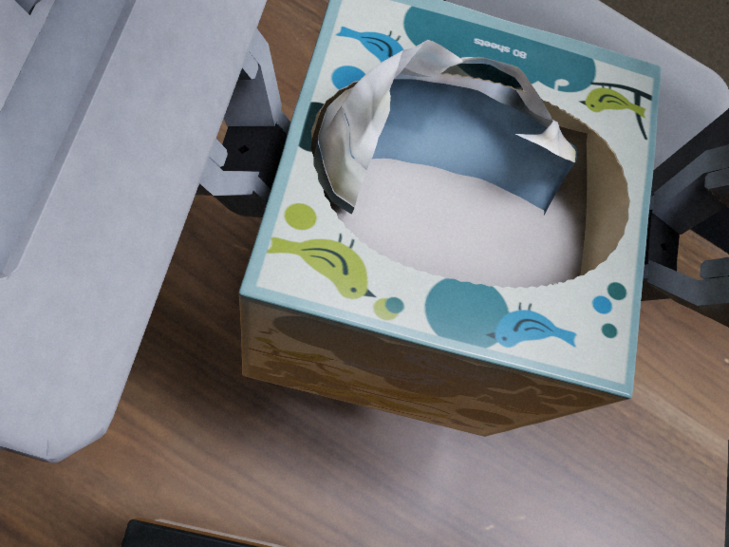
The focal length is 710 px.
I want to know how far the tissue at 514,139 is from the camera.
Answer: about 23.4 centimeters
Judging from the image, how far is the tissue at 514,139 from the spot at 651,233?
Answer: about 5.3 centimeters
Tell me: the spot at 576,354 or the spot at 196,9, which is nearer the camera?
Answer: the spot at 196,9
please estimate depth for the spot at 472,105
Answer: about 23.2 centimeters
